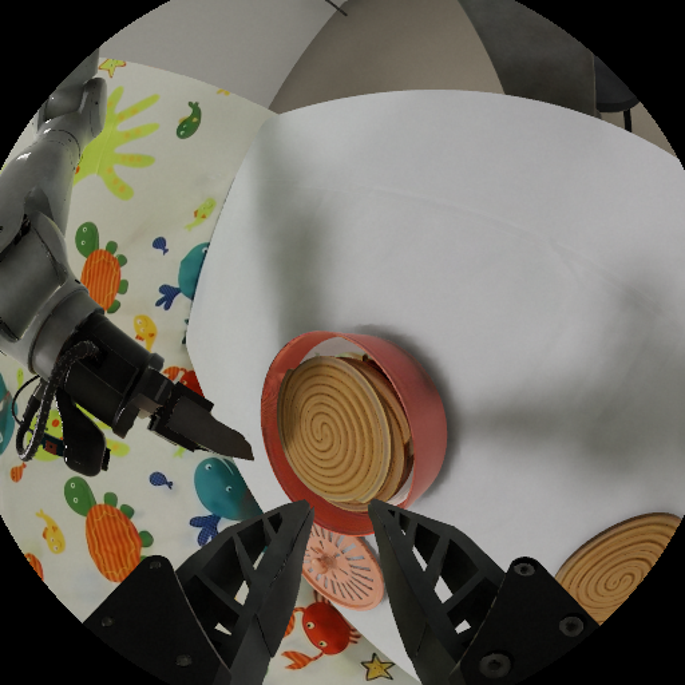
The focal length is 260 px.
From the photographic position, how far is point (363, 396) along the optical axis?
0.547ft

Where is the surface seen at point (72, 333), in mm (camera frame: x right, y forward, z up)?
(-173, 106, 6)

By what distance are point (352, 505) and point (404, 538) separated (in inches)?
5.34

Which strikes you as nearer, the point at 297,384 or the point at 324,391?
the point at 324,391

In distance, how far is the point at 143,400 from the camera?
113 millimetres

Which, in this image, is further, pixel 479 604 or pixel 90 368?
pixel 90 368

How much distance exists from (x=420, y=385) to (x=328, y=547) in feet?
0.753

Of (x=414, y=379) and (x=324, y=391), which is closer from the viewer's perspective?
(x=414, y=379)

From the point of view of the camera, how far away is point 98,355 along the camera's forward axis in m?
0.110

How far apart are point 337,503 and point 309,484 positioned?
0.030 m

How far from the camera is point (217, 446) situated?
16.7 cm

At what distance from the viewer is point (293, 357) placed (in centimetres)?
22.9

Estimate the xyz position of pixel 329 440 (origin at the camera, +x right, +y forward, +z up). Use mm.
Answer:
(-9, 186, -73)

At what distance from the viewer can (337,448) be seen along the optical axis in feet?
0.591

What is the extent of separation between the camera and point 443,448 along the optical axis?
159 millimetres

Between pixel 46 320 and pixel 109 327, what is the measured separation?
51mm

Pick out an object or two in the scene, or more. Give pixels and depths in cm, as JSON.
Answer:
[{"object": "pink slotted lid", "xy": [320, 561], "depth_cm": 22.3}, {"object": "brown mosquito coil", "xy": [324, 423], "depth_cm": 19.0}]

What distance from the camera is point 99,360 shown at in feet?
0.380
